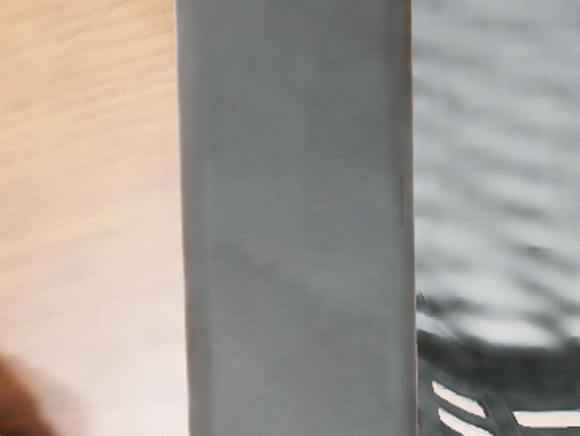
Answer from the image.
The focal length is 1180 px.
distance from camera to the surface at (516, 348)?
The surface at (516, 348) appears at a camera distance of 363 mm.

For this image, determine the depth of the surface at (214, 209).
The z-distance from the camera to the surface at (214, 209) is 99 mm.

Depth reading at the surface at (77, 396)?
From the viewpoint of this photo, the surface at (77, 396) is 383 mm away.

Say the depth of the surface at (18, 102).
As far as I can tell, the surface at (18, 102) is 373 mm from the camera.

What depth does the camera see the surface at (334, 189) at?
The surface at (334, 189) lies at roughly 99 mm from the camera.

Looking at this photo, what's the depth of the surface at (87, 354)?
In camera coordinates, the surface at (87, 354) has a depth of 382 mm.

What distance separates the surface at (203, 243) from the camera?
The surface at (203, 243) has a depth from the camera of 99 mm.

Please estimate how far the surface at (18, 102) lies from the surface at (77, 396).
From the surface at (18, 102) to the surface at (77, 396) it is 96 mm.

